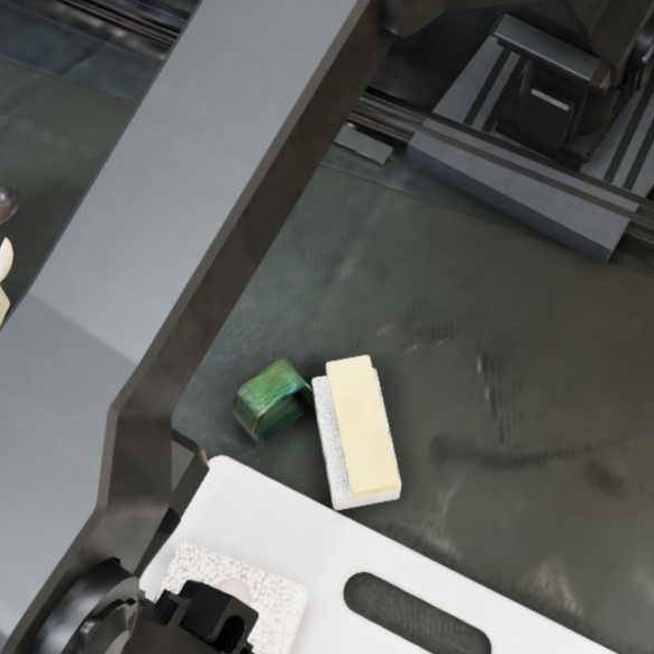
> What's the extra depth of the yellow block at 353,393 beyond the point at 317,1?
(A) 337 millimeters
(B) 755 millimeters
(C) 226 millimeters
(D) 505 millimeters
A
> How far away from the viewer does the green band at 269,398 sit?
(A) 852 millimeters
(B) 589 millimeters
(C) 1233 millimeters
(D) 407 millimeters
B
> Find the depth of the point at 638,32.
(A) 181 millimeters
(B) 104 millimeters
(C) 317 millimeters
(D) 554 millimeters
D
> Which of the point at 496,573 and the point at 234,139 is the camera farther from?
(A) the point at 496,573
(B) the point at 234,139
A
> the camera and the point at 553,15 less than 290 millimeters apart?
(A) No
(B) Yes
A
